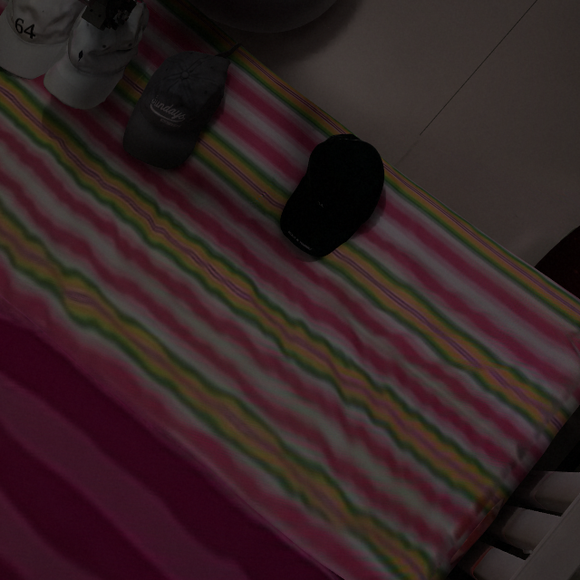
Query: The grey cap at pixel [165, 121] — depth?
a) 133 cm
b) 72 cm
c) 245 cm
Result: c) 245 cm
Query: the camera and the dark cap at pixel [323, 204] less than 200 cm apart?
a) Yes
b) No
Result: b) No
Query: how far away is point [111, 373] from the camera in this shot
a) 242 cm
b) 140 cm
c) 416 cm
d) 717 cm
Result: a) 242 cm
Query: Would you say point [62, 142] lies more than 600 cm from where the camera is?
a) Yes
b) No
Result: b) No
Query: Depth to point [429, 453], please.
a) 235 cm
b) 83 cm
c) 140 cm
d) 50 cm
Result: a) 235 cm
